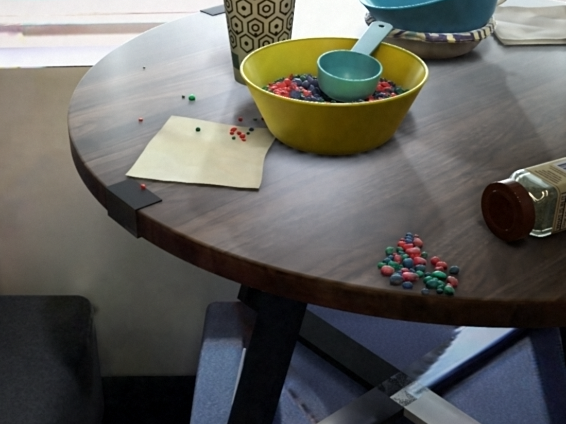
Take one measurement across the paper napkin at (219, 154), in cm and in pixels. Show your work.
Real size ≈ 11.4 cm
Endpoints: (147, 145), (263, 160)
Size in pixels = sqrt((263 - 147)^2 + (160 - 145)^2) = 117 px
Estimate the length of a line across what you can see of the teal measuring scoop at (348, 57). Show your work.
Real size ≈ 5.6 cm
Endpoints: (326, 52), (382, 66)
Size in pixels = sqrt((382 - 326)^2 + (66 - 52)^2) = 58 px
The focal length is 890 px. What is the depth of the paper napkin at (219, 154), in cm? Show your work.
Distance = focal length * real size / size in pixels = 890 * 11.4 / 117 = 86.7 cm
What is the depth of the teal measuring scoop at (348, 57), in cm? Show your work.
Distance = focal length * real size / size in pixels = 890 * 5.6 / 58 = 85.9 cm
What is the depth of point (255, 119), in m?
0.896
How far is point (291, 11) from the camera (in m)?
0.946
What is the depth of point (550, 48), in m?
1.070
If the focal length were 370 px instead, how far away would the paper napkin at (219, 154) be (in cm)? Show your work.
Distance = focal length * real size / size in pixels = 370 * 11.4 / 117 = 36.1 cm
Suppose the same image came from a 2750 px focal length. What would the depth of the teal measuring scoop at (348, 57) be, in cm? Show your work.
Distance = focal length * real size / size in pixels = 2750 * 5.6 / 58 = 265.5 cm
